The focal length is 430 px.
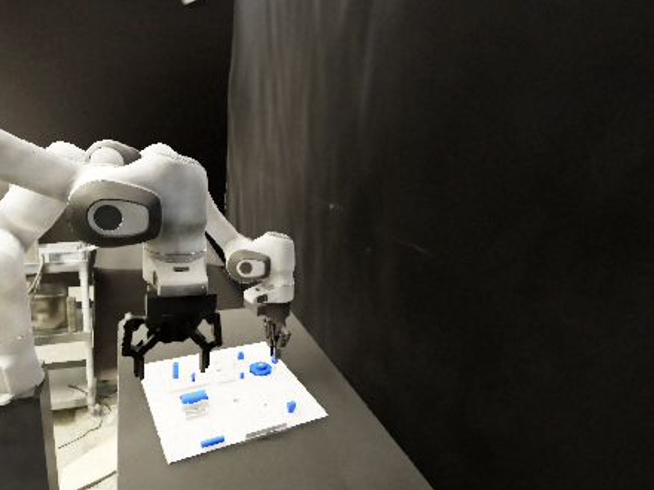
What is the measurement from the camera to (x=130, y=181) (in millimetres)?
537

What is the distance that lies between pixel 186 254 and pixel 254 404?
595mm

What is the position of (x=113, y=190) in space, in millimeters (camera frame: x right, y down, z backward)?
(-264, -67, -519)

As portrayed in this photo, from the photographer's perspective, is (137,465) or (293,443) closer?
(137,465)

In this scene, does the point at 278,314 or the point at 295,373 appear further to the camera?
the point at 295,373

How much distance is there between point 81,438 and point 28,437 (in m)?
1.092

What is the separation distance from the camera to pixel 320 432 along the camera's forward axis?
1.009 meters

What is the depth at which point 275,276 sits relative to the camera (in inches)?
44.01

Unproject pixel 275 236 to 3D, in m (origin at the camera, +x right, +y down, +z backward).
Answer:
(-0.137, -0.021, -1.106)

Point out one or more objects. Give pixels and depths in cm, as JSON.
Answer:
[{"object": "white task board", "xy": [238, 403], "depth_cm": 104.3}]

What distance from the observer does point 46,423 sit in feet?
3.545

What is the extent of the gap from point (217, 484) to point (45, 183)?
0.632 meters

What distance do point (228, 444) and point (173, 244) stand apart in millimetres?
559

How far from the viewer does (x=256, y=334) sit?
4.664 ft

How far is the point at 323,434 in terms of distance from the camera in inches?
39.59

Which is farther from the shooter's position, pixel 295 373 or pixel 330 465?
pixel 295 373

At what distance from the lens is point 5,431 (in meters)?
0.991

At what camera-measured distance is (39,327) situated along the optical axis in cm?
190.8
